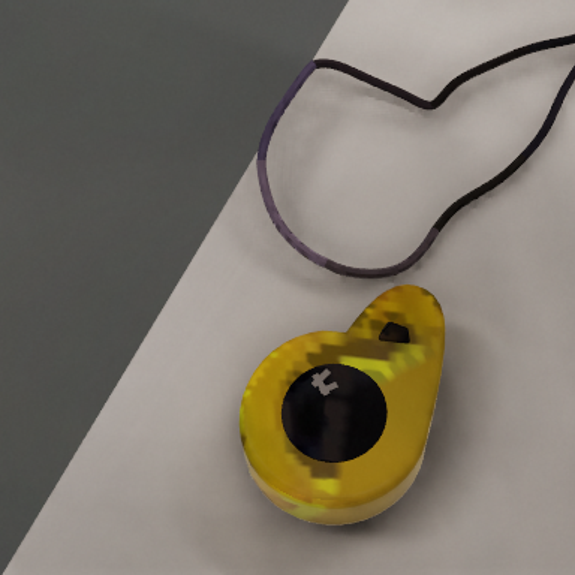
Width of the small yellow tape measure please.
5.3 centimetres

